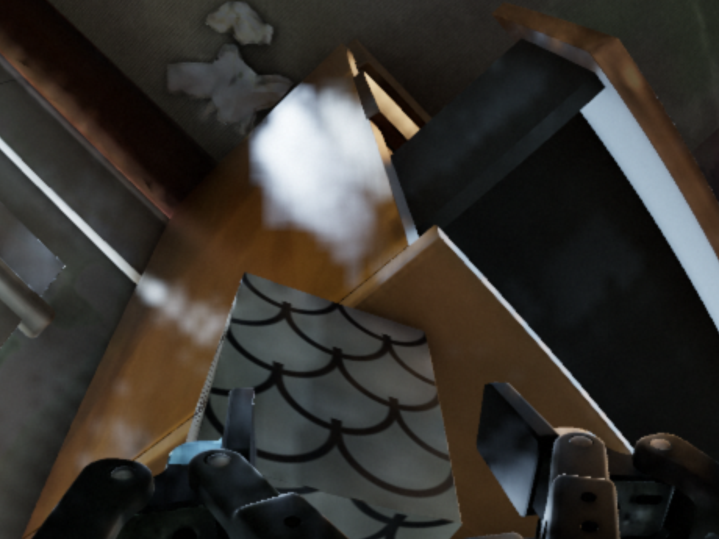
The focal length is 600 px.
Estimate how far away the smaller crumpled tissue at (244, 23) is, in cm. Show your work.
Real size: about 10.9 cm
Edges: (215, 9), (271, 37)
Size in the image = sqrt((271 - 215)^2 + (37 - 9)^2) = 63 px
Depth = focal length * real size / size in the image = 600 * 10.9 / 63 = 103.8 cm
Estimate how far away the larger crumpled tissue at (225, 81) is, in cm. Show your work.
Real size: about 12.2 cm
Edges: (205, 115), (241, 56)
Size in the image = sqrt((241 - 205)^2 + (115 - 56)^2) = 69 px
Depth = focal length * real size / size in the image = 600 * 12.2 / 69 = 106.1 cm
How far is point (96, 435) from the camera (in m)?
0.54
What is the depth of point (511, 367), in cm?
33.7
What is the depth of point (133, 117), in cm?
112.6
